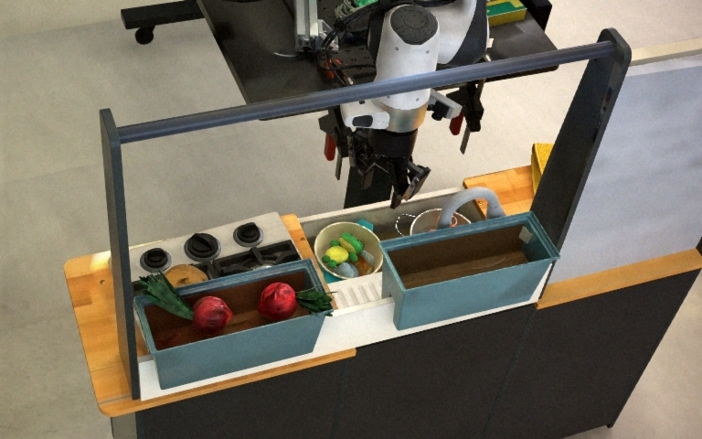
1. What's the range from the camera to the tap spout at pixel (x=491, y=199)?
1.62 m
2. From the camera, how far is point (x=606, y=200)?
1.66 m
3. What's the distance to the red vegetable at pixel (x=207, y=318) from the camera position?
1.46 m
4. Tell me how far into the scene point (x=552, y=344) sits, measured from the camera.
1.90 m
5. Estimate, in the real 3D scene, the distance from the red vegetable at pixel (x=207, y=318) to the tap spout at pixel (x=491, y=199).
0.48 m
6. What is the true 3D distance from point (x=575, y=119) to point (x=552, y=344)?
0.52 m
